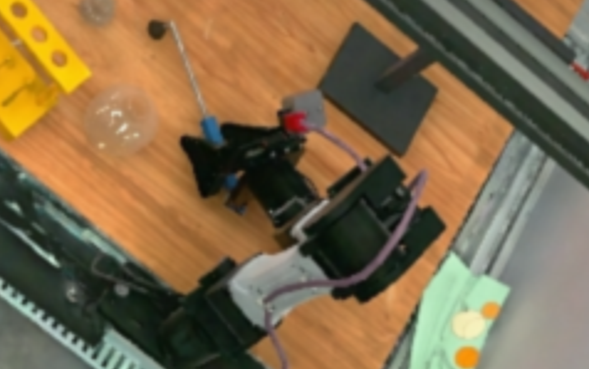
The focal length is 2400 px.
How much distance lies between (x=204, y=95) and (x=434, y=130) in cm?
31.0

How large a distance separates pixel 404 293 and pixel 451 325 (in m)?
0.065

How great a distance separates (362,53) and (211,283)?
18.07 inches

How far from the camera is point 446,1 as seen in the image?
5.148ft

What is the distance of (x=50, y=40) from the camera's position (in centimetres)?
248.8

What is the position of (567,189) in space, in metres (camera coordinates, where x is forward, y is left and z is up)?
(2.887, -0.327, -0.006)

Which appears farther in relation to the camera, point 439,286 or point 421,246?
point 439,286

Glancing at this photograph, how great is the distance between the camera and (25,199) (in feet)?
8.259

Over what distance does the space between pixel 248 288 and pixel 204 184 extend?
0.816ft

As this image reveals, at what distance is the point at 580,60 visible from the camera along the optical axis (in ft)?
9.997

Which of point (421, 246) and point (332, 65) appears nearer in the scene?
point (421, 246)

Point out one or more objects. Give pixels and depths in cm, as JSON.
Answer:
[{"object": "dark grey stand", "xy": [355, 85], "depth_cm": 278.4}, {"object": "yellow test tube rack", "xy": [18, 85], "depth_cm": 254.1}, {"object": "light green cloth", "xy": [431, 360], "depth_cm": 270.8}, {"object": "clear glass flask", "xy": [132, 122], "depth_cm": 254.8}]

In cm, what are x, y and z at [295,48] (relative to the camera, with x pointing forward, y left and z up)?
(277.3, -0.1, 15.7)

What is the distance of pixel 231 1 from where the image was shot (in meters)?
2.747

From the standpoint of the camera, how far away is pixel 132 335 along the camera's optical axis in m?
2.515

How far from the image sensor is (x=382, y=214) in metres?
2.291

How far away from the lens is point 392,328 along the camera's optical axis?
271.2cm
